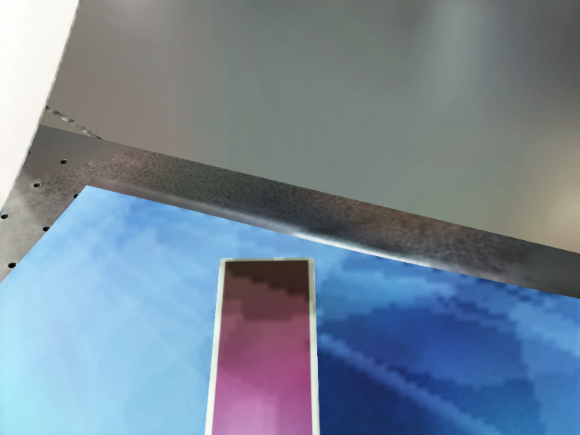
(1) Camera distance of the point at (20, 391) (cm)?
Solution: 29.7 cm
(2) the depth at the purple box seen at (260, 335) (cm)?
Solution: 23.9 cm
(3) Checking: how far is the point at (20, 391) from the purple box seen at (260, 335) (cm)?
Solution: 13.0 cm
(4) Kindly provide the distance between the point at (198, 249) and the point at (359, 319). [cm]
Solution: 9.7 cm
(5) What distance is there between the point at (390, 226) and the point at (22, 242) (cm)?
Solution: 20.6 cm
